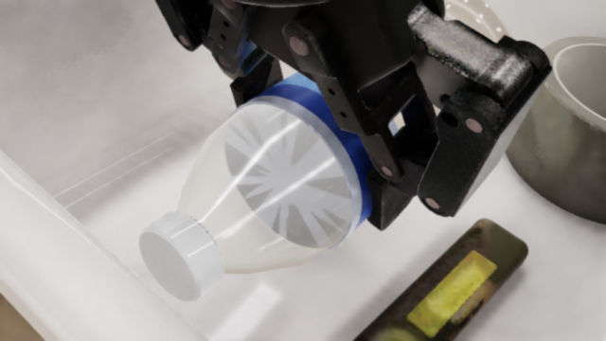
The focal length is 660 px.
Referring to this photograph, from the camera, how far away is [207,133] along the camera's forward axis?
31.8cm

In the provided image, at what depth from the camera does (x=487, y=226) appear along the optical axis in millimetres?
279

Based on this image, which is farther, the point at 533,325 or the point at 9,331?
the point at 533,325

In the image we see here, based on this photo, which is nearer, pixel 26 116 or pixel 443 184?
pixel 443 184

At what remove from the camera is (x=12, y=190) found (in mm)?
146

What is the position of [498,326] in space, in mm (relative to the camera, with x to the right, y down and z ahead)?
(77, 61, 259)

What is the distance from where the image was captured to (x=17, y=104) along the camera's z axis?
0.240 meters

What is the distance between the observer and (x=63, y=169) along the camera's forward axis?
0.272 meters

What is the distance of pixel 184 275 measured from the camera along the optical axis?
200 mm

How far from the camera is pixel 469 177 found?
0.174m

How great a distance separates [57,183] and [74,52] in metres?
0.057

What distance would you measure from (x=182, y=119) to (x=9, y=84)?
0.307 ft

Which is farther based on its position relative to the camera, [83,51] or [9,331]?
[83,51]

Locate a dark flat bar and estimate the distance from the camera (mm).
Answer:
(442,317), 240 mm

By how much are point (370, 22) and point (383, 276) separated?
0.454ft

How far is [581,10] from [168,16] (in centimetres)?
25.7

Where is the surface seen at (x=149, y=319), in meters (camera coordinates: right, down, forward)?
(-0.030, 0.029, 0.128)

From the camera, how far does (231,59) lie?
0.762 feet
